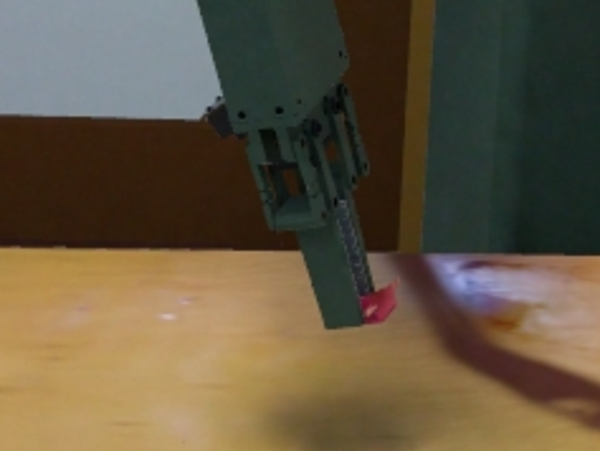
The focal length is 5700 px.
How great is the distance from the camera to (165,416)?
10.927 ft

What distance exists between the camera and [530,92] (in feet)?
12.467

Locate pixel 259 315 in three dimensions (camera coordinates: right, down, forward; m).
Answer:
(-0.025, 0.055, 3.467)

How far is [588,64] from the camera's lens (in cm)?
380.7

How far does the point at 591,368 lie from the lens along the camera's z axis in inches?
134.54

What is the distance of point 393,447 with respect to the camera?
10.848 ft

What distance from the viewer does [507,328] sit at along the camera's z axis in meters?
3.466

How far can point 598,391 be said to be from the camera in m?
3.388

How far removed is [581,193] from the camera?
151.38 inches

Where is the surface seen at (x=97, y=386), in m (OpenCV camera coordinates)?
(-0.120, 0.095, 3.365)

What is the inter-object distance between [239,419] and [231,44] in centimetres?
26.4

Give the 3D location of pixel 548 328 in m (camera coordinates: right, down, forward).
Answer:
(0.151, 0.062, 3.468)

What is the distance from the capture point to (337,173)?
3.260 meters
